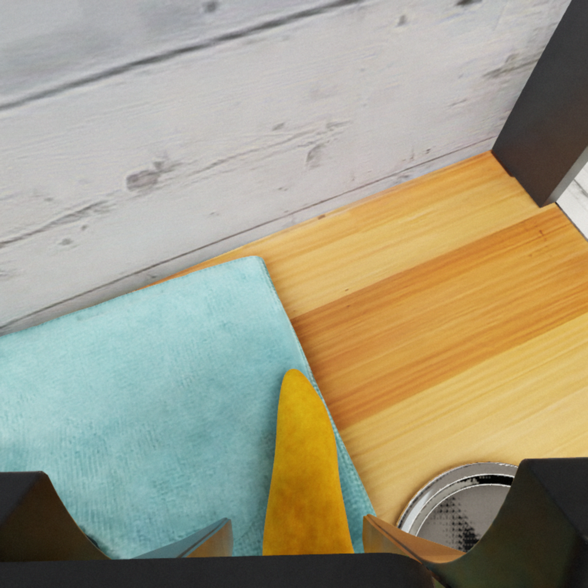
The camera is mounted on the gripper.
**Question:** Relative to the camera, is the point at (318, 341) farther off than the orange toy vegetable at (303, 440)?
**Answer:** yes

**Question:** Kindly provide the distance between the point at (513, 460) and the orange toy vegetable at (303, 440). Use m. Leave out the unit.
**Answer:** 0.101

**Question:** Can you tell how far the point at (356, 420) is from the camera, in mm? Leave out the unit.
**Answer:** 204

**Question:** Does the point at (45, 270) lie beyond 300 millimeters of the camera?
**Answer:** no

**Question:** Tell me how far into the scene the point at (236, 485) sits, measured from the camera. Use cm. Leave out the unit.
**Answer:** 18.6

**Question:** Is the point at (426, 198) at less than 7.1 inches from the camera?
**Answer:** no

